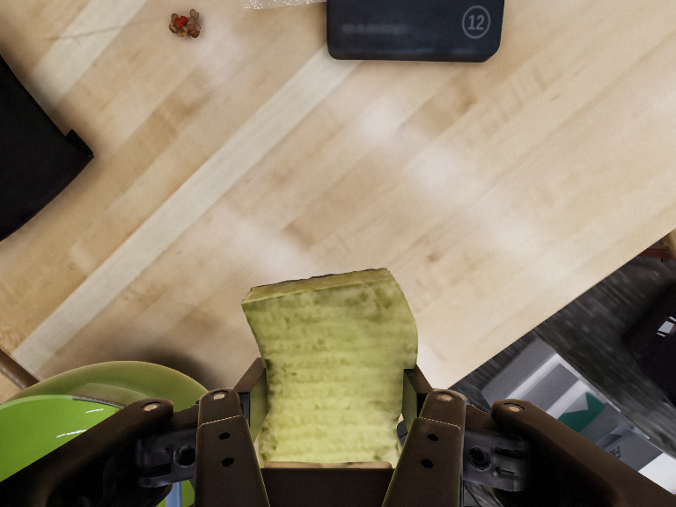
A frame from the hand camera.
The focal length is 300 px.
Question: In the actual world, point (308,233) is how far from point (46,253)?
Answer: 22.5cm.

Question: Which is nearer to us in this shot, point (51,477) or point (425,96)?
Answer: Point (51,477).

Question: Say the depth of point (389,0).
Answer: 20.0cm.

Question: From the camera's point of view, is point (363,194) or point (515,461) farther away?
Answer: Point (363,194).

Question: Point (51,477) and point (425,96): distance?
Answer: 26.5cm.

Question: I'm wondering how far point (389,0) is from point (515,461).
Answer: 25.4cm.

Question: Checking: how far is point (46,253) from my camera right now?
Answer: 25.8cm.

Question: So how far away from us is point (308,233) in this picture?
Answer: 25.1cm.

